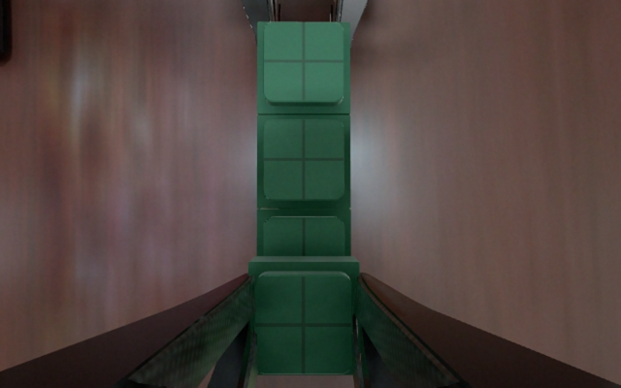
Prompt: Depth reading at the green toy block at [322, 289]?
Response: ~8.2 cm

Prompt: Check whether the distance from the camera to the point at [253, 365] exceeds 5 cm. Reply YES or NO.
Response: YES

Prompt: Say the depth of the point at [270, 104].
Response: ~10.2 cm

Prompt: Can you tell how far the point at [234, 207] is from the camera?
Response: ~21.6 cm

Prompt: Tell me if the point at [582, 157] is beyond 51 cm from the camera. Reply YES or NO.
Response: NO

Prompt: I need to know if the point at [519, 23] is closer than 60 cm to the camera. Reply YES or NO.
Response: YES

